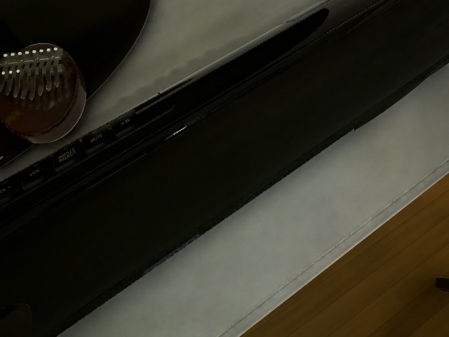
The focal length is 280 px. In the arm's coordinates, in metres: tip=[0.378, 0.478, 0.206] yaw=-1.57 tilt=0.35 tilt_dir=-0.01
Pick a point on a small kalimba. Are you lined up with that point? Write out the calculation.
Small kalimba: pixel (41, 102)
Where the gripper would land: (228, 285)
Gap right in the picture: about -0.126 m
Gap up in the picture: about 0.114 m
Picture right, in the arm's axes = (cos(yaw), sin(yaw)) = (cos(-1.57), sin(-1.57)) = (0.001, -1.000)
Picture up, in the arm's axes = (-sin(yaw), cos(yaw)) = (1.000, 0.001)
Move = gap right * picture right + gap up * picture up = -0.126 * (0.001, -1.000) + 0.114 * (1.000, 0.001) = (0.114, 0.126) m
New position = tip + move = (0.378, 0.478) + (0.114, 0.126) = (0.492, 0.604) m
Length of the move = sqrt(0.114^2 + 0.126^2) = 0.170 m
Lined up (within 0.02 m)? 0.170 >= 0.02, so no
